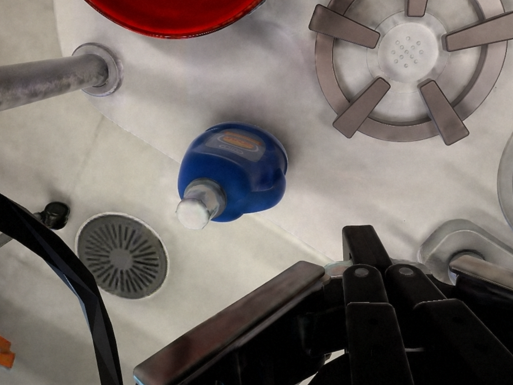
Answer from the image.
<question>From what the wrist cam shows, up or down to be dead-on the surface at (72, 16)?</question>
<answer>up</answer>
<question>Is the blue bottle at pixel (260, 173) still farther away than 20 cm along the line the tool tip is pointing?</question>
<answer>Nope.</answer>
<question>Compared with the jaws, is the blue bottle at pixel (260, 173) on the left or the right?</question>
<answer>left</answer>
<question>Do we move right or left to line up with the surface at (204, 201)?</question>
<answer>left</answer>
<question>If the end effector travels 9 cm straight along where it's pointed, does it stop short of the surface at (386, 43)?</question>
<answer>Yep.</answer>
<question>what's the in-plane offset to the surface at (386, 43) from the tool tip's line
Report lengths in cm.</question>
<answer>right: 4.1 and up: 8.7</answer>
